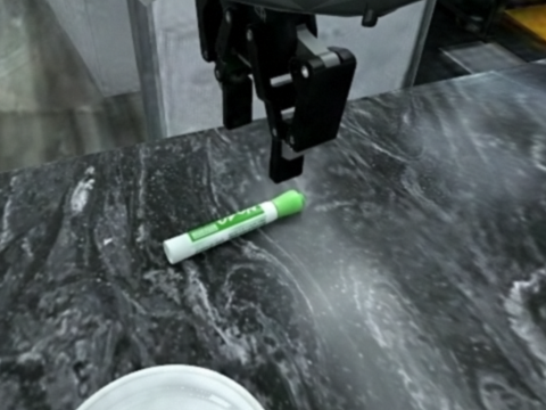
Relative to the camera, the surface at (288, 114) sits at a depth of 21.0 inches.
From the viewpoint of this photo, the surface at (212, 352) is 13.4 inches away.
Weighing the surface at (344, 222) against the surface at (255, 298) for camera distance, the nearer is the surface at (255, 298).
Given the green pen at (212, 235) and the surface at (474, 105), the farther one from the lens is the surface at (474, 105).
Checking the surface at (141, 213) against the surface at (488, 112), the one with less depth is the surface at (141, 213).
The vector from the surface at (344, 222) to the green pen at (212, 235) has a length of 4.4 inches.
